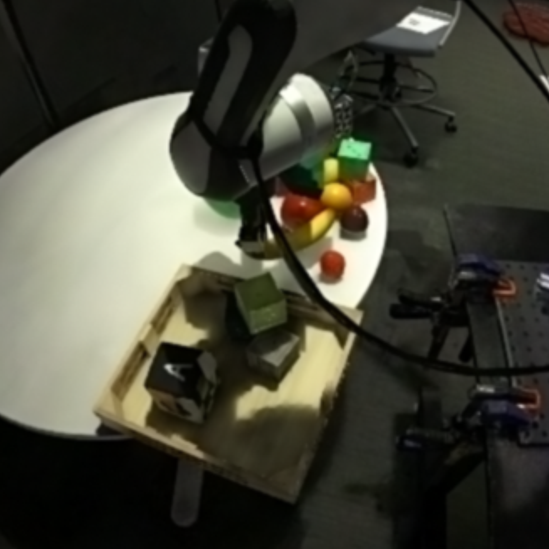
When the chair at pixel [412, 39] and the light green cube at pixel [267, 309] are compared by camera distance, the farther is the chair.
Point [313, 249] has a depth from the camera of 83.0 centimeters.
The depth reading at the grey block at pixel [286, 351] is 63.3 centimeters.
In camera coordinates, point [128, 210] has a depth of 94.3 centimeters.
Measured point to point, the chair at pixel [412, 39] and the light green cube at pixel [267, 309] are 170.4 centimeters apart.
